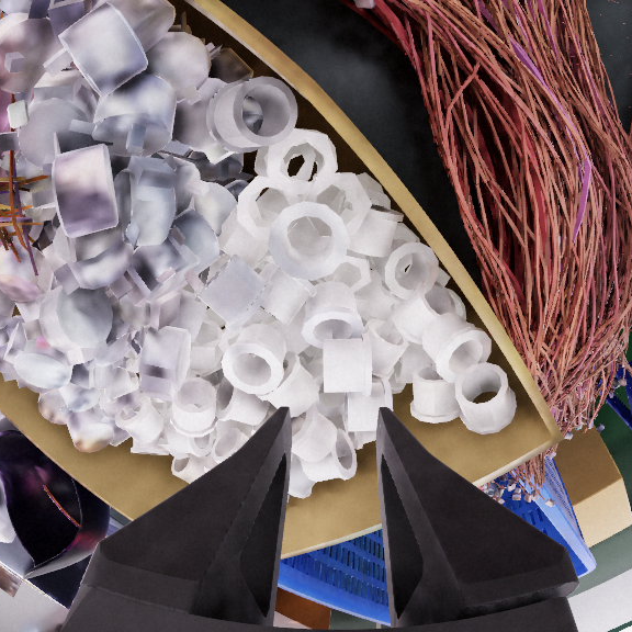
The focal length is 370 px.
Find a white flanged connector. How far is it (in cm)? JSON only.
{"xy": [356, 359], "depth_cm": 13.0}
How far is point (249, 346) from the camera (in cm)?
12.7
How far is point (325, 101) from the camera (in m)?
0.071
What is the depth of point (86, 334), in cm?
10.2
